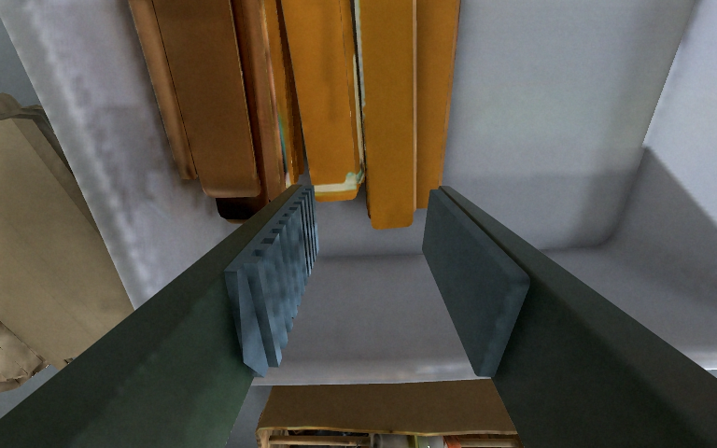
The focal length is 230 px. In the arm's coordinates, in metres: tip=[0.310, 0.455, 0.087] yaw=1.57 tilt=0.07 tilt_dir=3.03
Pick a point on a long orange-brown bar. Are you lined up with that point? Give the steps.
Long orange-brown bar: at (196, 131)
Spot straight below the gripper: (366, 182)
Gap right in the picture ~ -0.071 m
Gap up in the picture ~ 0.028 m
Picture right, in the arm's axes = (cos(yaw), sin(yaw)) = (cos(1.57), sin(1.57)) = (0.001, 1.000)
Picture up, in the arm's axes = (-sin(yaw), cos(yaw)) = (-1.000, 0.001)
Move = gap right * picture right + gap up * picture up = -0.071 * (0.001, 1.000) + 0.028 * (-1.000, 0.001) = (-0.028, -0.071) m
New position = tip + move = (0.310, 0.455) + (-0.028, -0.071) = (0.282, 0.384) m
Length of the move = sqrt((-0.028)**2 + (-0.071)**2) = 0.076 m
Lined up (within 0.02 m)? 0.076 >= 0.02, so no
